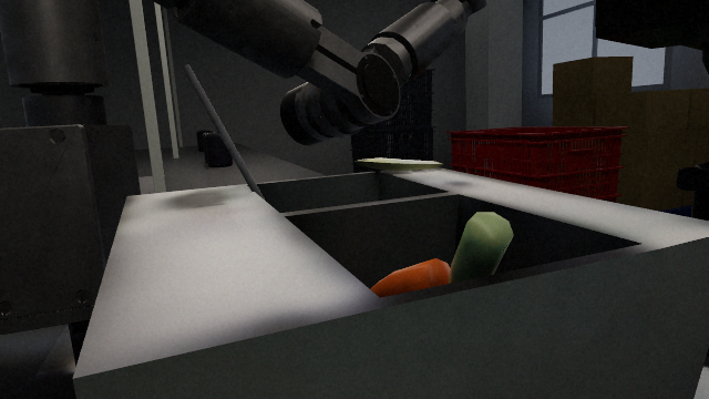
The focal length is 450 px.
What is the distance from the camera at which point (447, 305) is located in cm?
8.2

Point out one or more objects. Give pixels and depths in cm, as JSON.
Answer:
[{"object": "dark grey rod", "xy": [214, 118], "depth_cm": 17.5}]

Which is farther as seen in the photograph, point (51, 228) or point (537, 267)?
point (51, 228)

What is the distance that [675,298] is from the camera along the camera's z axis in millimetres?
107

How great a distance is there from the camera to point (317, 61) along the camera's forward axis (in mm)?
364

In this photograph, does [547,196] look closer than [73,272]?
Yes

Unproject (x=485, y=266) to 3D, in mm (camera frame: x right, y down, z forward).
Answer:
(26, 13, 91)

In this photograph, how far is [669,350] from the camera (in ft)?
0.368

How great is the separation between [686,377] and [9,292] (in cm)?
22.3

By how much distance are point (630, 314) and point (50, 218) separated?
191 millimetres

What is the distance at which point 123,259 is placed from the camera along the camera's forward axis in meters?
0.108

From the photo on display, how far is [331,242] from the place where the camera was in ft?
0.494

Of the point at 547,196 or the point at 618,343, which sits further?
the point at 547,196

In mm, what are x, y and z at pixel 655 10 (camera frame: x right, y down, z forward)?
(259, -162, 390)

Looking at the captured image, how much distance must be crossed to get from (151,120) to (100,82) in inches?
45.82

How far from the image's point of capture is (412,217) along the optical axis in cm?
16.0

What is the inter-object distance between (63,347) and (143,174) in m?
1.670

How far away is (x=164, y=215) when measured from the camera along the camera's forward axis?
5.90 inches
